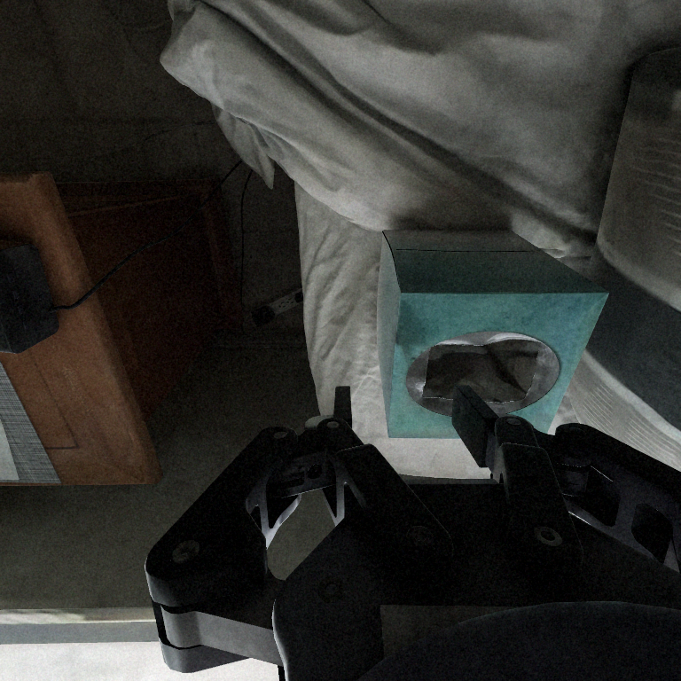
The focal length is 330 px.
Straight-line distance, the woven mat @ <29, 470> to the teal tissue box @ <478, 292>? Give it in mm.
647 millimeters
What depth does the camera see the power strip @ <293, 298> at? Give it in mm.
1007 millimeters
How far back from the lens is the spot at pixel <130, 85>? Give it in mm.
785 millimeters
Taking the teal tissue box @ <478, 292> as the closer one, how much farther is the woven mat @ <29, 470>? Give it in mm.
309 millimeters
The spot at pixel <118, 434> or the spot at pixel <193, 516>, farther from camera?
the spot at pixel <118, 434>
